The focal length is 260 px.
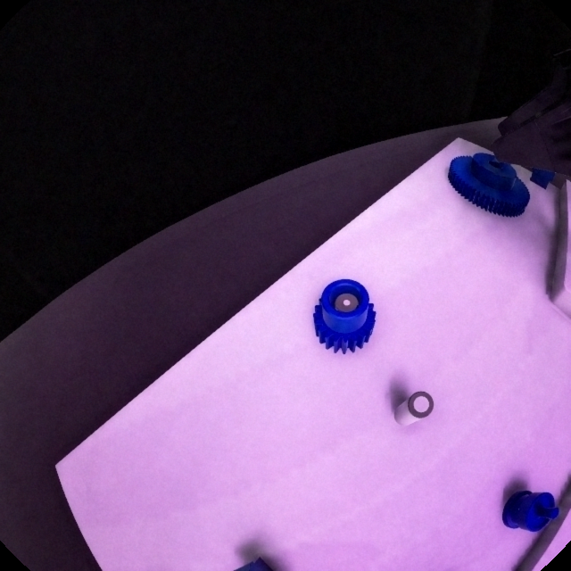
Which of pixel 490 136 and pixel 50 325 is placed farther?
pixel 490 136

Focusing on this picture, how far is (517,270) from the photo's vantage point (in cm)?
9.7

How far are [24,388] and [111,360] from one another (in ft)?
0.31

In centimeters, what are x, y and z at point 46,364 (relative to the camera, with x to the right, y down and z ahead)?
(-15.8, 5.2, 11.8)

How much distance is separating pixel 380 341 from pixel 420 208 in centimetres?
8.7

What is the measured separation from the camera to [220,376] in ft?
0.31

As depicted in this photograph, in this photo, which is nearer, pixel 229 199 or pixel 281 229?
pixel 281 229

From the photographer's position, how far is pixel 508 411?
0.210 ft

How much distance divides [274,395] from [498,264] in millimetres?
122

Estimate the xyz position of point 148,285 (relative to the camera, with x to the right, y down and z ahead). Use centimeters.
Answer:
(-8.1, 0.0, 14.1)

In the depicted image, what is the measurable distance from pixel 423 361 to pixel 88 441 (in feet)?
0.48

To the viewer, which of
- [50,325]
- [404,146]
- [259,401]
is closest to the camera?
[259,401]

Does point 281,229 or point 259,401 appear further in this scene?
point 281,229

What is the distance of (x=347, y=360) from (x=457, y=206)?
11.6 cm

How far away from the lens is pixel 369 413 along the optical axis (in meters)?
0.08

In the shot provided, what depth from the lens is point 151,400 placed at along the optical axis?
0.09 meters

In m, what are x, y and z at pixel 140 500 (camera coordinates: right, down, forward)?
(-0.055, 0.082, 0.066)

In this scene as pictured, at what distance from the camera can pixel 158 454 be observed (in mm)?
78

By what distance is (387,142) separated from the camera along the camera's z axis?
20.1 centimetres

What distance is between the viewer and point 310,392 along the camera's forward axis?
86mm

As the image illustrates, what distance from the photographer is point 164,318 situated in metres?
0.12

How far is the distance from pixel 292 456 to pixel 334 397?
0.03 meters

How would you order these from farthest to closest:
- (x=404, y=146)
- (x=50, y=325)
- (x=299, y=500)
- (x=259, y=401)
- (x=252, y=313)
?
(x=404, y=146) → (x=50, y=325) → (x=252, y=313) → (x=259, y=401) → (x=299, y=500)
